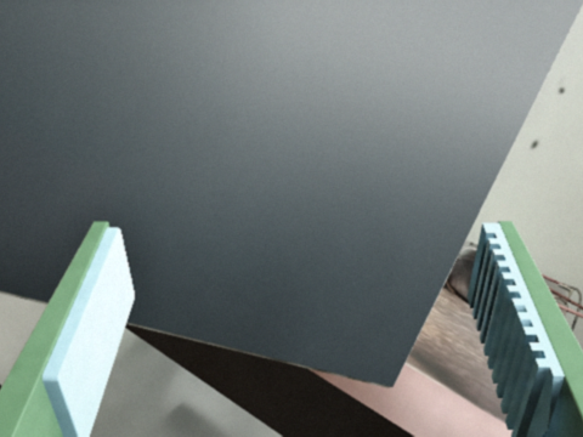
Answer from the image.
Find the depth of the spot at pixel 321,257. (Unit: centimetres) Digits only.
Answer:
20.0
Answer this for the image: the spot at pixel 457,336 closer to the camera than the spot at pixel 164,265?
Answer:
no
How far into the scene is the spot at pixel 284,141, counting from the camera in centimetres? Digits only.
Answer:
18.5
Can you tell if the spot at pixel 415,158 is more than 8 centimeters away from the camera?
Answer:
yes
